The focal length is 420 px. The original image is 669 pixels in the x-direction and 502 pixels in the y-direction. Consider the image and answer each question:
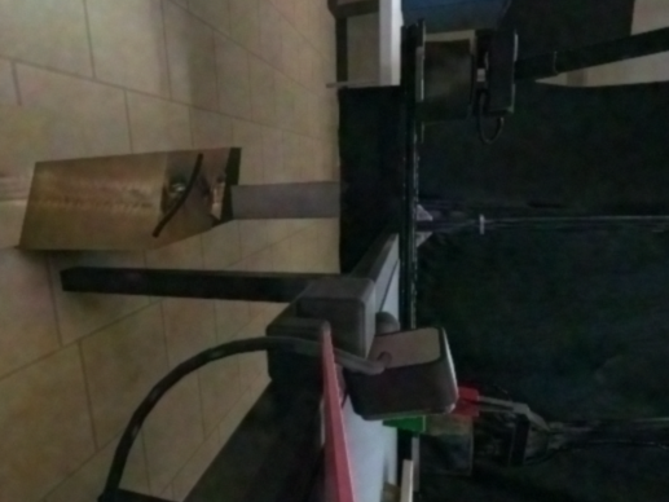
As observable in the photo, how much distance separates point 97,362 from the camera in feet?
3.287

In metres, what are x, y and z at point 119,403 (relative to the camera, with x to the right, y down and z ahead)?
(-0.613, 0.426, 1.082)

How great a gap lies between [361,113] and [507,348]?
512 millimetres

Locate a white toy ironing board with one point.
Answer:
(403,496)

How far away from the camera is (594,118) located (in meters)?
0.822

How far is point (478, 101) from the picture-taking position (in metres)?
0.609

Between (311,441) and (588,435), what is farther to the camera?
(588,435)

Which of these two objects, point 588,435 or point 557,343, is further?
point 557,343

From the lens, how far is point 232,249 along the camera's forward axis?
1798 mm

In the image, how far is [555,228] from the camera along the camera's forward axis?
74.1cm

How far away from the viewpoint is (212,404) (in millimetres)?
1623

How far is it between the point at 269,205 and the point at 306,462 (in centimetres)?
90.1

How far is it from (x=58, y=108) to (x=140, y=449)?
966 mm

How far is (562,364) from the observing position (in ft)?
2.879

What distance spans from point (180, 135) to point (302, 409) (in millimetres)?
1418

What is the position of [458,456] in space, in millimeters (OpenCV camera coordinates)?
(169, 304, 645)

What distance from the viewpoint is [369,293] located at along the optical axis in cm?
20.6

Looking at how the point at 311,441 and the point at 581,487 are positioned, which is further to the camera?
the point at 581,487
